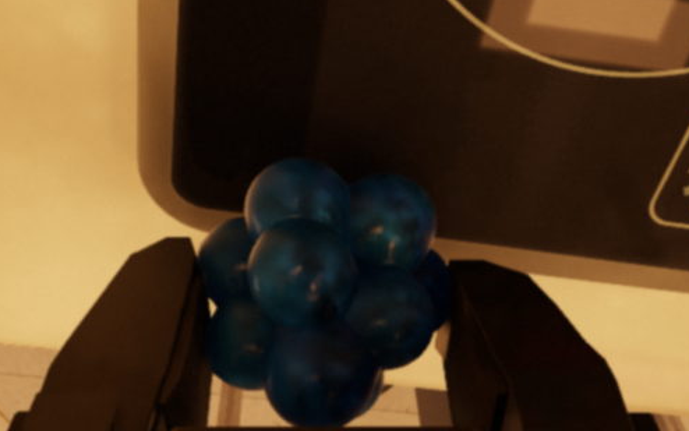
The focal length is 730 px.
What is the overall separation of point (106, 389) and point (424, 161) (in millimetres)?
79

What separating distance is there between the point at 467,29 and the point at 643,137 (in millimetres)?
44

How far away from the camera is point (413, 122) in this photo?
143mm

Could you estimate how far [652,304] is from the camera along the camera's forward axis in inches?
7.09

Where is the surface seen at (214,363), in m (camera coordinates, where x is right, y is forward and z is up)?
(-0.021, 0.114, -0.023)

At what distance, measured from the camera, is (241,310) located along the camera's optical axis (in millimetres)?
114

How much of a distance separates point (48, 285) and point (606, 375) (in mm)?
128

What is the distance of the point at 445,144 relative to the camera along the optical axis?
0.479 ft

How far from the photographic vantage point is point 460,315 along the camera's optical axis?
116mm

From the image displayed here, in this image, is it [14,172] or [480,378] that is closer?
[480,378]

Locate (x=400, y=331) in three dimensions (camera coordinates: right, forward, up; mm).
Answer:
(8, 109, -17)

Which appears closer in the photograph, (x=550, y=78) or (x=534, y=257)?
(x=550, y=78)

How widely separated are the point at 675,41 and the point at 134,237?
11.7 cm

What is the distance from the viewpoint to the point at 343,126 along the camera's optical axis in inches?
5.62

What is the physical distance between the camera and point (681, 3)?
0.13 metres

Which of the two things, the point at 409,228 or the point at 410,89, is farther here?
the point at 410,89

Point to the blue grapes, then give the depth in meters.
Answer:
[368, 308], 0.109 meters

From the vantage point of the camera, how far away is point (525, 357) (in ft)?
0.33
